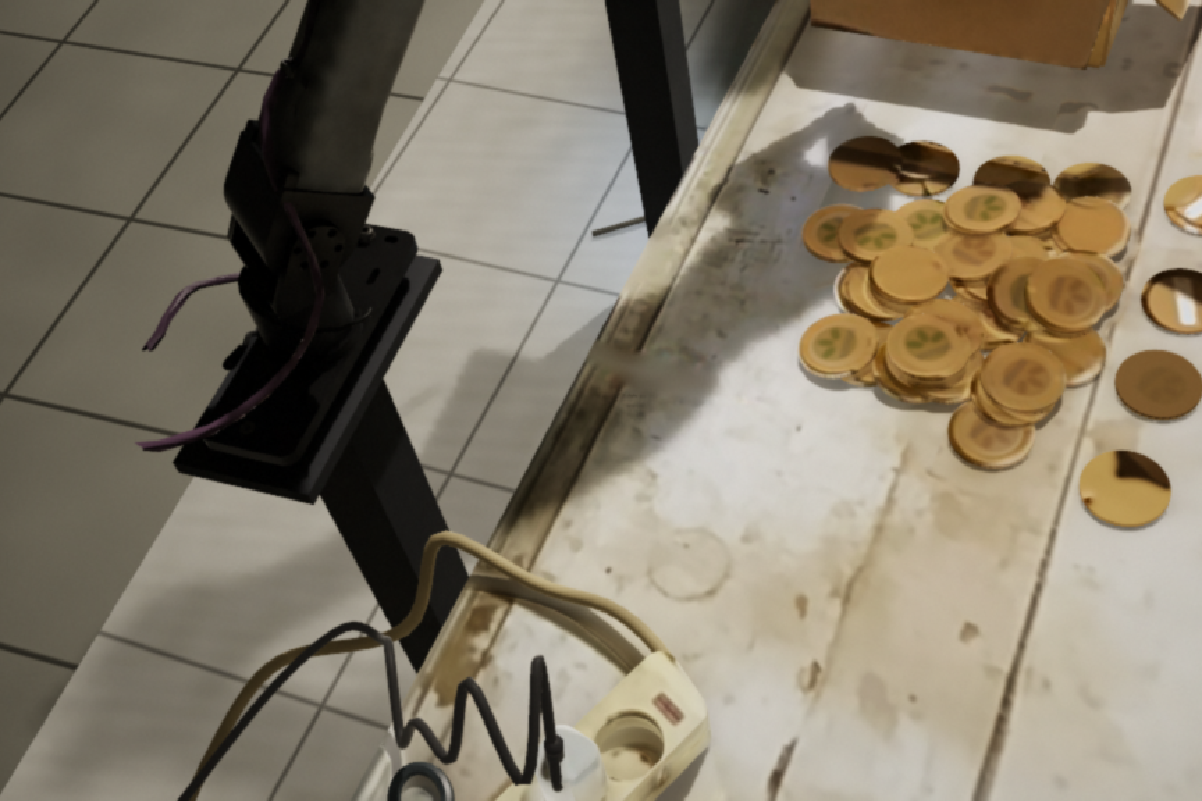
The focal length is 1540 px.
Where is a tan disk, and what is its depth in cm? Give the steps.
Position in the image: (1087, 220)
Endpoints: (1058, 222), (1130, 229)
Apparent size = sqrt((1130 - 1058)^2 + (229 - 222)^2) = 72 px
Actual size: about 4.9 cm
Distance = focal length * actual size / apparent size = 1540 * 4.9 / 72 = 104.8 cm
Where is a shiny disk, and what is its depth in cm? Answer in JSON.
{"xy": [1169, 296], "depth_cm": 103.0}
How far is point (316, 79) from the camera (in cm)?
88.6
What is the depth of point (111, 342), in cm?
190.5
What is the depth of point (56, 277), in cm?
198.3
